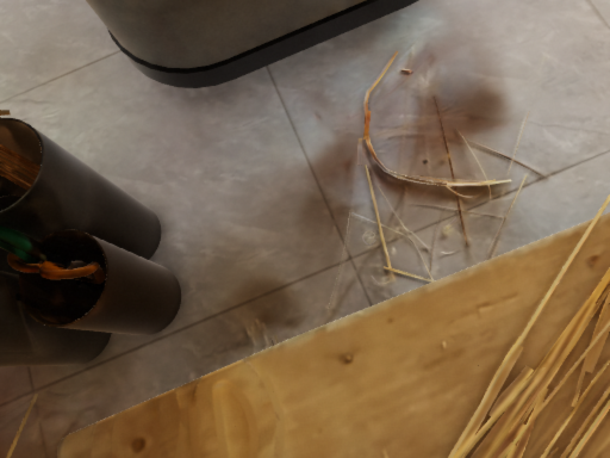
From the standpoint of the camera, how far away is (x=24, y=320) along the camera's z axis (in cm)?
53.0

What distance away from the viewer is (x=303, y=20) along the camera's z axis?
677 millimetres

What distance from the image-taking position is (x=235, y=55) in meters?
0.69

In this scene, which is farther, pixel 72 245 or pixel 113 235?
pixel 113 235

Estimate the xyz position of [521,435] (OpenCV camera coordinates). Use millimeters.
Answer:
(106, 101, 236)

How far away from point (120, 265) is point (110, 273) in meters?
0.03

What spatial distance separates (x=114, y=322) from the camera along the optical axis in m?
0.57

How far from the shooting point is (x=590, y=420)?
233mm

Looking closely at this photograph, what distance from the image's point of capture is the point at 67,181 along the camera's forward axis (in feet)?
1.67

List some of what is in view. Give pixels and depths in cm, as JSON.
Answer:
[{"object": "stick", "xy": [601, 415], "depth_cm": 23.4}]

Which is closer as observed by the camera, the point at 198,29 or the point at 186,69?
the point at 198,29

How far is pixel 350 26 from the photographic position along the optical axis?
72.2cm

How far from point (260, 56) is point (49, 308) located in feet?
1.45

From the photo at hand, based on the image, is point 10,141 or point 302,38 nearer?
point 10,141

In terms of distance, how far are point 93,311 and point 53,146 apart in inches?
6.98

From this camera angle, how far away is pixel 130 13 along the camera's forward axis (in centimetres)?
59.3

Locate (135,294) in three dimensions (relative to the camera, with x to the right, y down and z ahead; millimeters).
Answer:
(-202, 77, 572)

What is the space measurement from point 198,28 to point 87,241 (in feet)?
0.99
